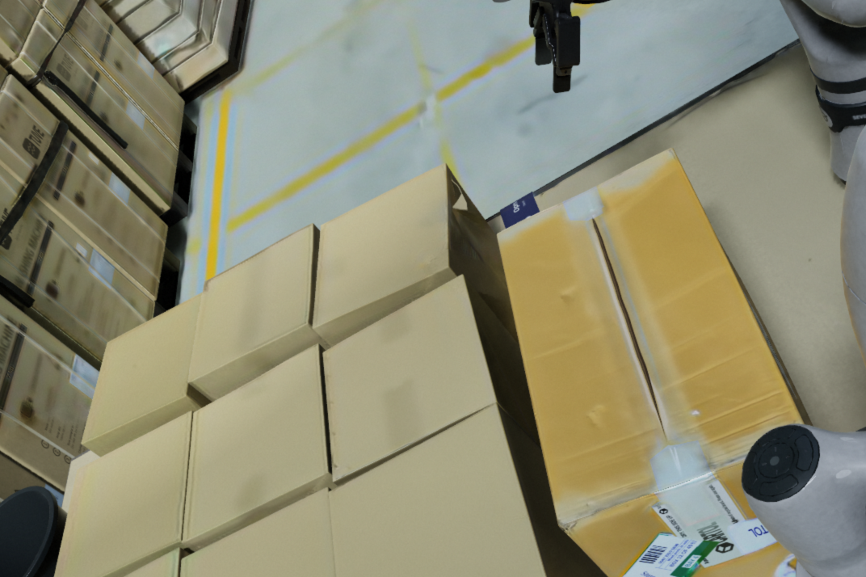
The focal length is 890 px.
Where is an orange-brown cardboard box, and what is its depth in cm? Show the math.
Position in the image: (619, 381)
Opposite edges: (544, 461), (777, 349)
Apparent span = sqrt((777 - 544)**2 + (461 - 349)**2) = 259 px
Actual span ~ 26.2 cm
Distance = focal length * actual span / apparent span = 890 * 26.2 / 259 = 90.0 cm
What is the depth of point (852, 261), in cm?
51.5
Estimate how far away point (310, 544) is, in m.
1.150
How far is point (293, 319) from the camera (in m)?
1.473
